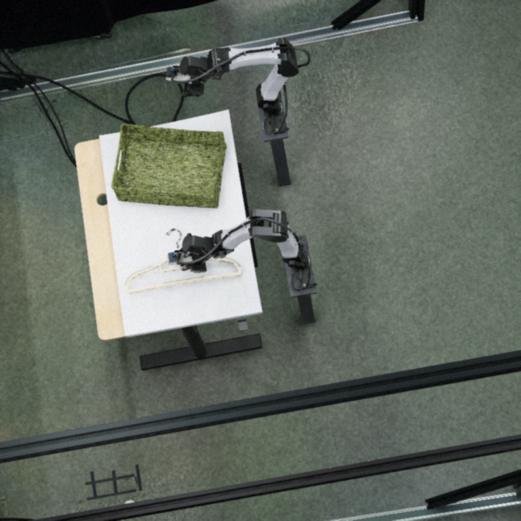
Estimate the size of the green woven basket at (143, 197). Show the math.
Physical span ≈ 39.6 cm
Opposite edges: (115, 162), (223, 170)
Span in the image = √((223 - 115)² + (170 - 162)²) = 108 px
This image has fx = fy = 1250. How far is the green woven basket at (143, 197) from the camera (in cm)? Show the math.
Depth = focal length · physical span / span in the image = 1250 · 39.6 / 108 = 458.3 cm
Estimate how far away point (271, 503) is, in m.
4.89
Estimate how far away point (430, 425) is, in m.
4.94
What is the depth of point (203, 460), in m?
4.96
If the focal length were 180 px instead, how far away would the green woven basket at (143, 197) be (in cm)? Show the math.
Depth = focal length · physical span / span in the image = 180 · 39.6 / 108 = 66.0 cm
